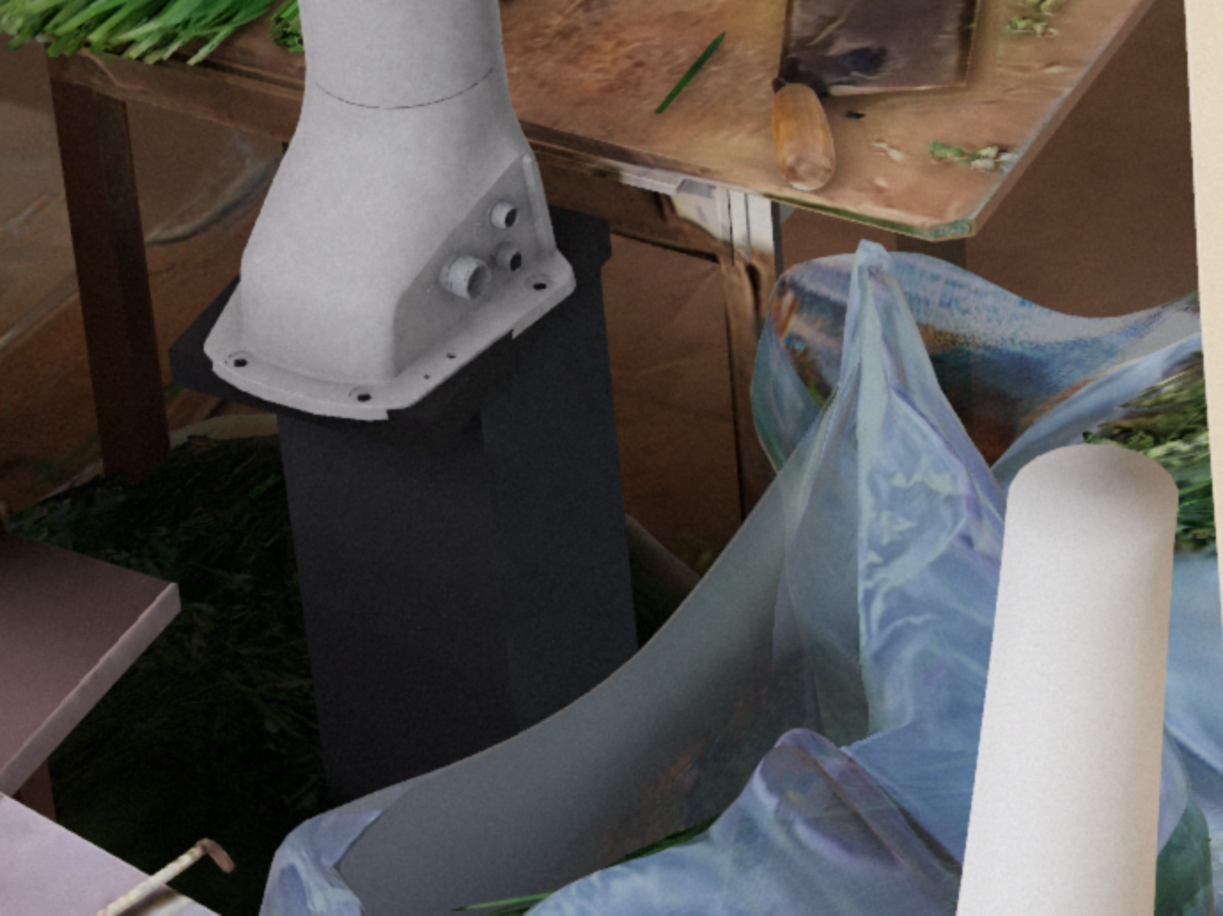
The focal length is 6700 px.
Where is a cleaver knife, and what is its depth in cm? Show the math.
Position in the image: (888, 9)
Opposite edges: (783, 32), (967, 66)
Span in the image = √((967 - 783)² + (66 - 32)²) = 187 px
True span ≈ 11.5 cm
Depth = focal length × true span / span in the image = 6700 × 11.5 / 187 = 412.0 cm
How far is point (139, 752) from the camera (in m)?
4.062
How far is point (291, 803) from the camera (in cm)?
400.6
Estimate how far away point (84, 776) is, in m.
4.070
